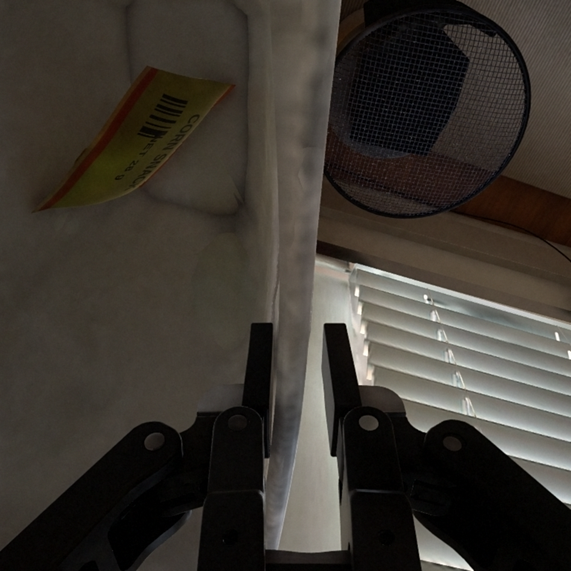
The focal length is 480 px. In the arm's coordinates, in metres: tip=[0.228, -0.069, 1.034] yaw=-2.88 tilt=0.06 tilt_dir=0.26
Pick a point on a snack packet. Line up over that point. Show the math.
Snack packet: pixel (162, 127)
Where the gripper would land: (315, 32)
Gap right in the image ≈ -0.093 m
Gap up in the image ≈ 0.022 m, ignoring height (the point only appears below the landing spot because of the viewpoint)
Image right, in the arm's axes = (cos(yaw), sin(yaw)) = (cos(-2.88), sin(-2.88)) = (-0.966, -0.259)
Image up, in the arm's axes = (-sin(yaw), cos(yaw)) = (0.259, -0.966)
Move = gap right × image right + gap up × image up = -0.093 × (-0.966, -0.259) + 0.022 × (0.259, -0.966) = (0.096, 0.003) m
Target = tip + move = (0.228, -0.069) + (0.096, 0.003) = (0.324, -0.066) m
Distance to move = √(0.096² + 0.003²) = 0.096 m
Lined up before the move (within 0.02 m)? 0.096 ≥ 0.02, so no
